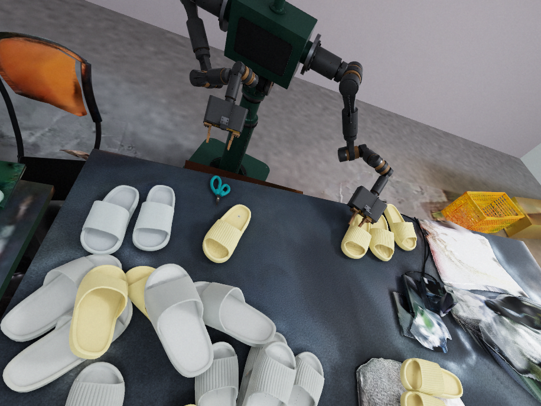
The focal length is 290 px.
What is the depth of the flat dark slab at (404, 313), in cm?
103.7
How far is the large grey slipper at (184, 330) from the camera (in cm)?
71.5
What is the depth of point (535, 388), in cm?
104.4
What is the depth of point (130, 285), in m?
0.758
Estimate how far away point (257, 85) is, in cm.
139.9
